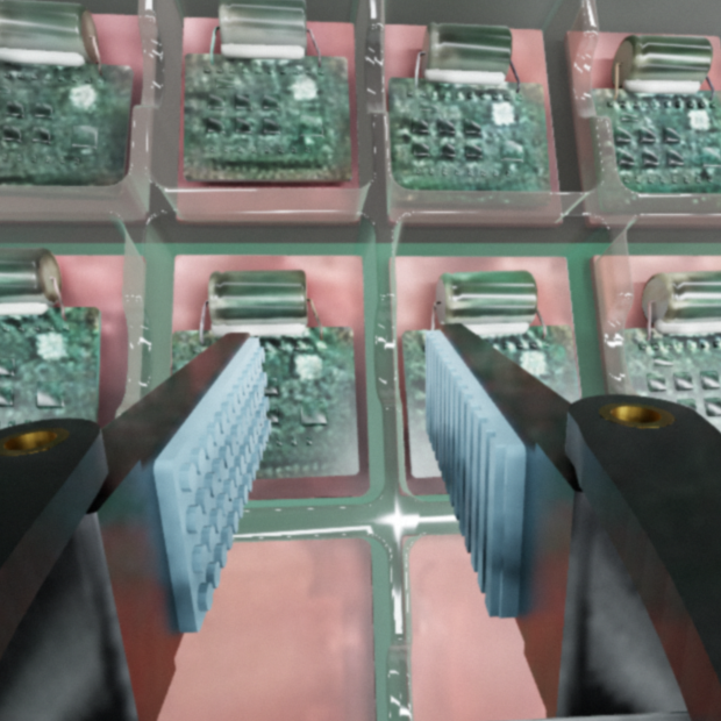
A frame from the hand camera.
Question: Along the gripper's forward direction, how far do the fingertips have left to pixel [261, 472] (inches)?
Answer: approximately 1.3 in

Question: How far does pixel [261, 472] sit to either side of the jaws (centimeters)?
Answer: left: 2.4 cm

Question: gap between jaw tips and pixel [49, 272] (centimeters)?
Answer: approximately 10.0 cm

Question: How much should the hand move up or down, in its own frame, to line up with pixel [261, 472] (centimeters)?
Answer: down: 3.5 cm

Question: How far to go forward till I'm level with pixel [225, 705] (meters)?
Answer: approximately 0.007 m

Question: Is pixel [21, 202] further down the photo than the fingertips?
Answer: no

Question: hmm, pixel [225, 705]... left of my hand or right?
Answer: left

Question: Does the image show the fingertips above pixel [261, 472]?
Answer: yes

